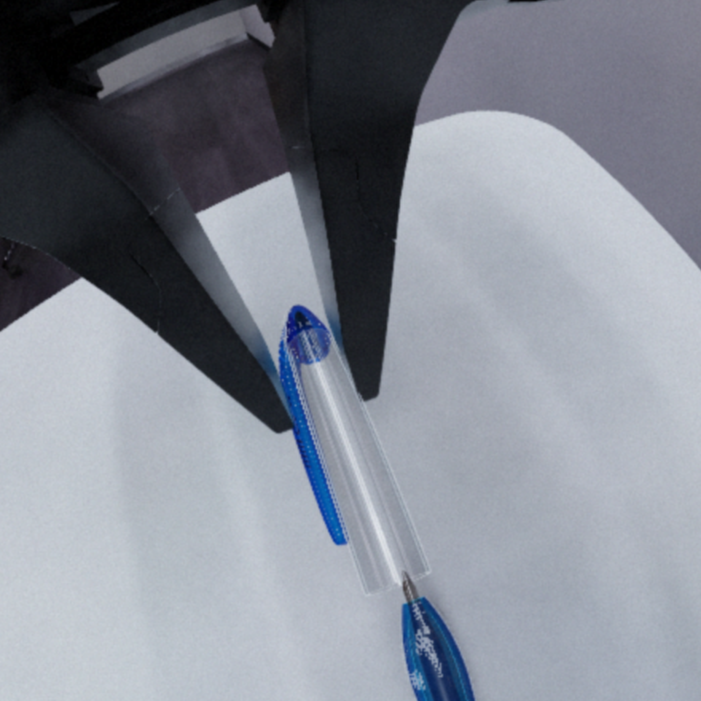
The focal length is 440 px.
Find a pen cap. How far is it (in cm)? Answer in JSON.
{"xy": [368, 488], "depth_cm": 7.1}
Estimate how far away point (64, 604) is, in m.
0.14
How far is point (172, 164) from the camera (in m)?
1.67
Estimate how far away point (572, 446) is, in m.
0.12
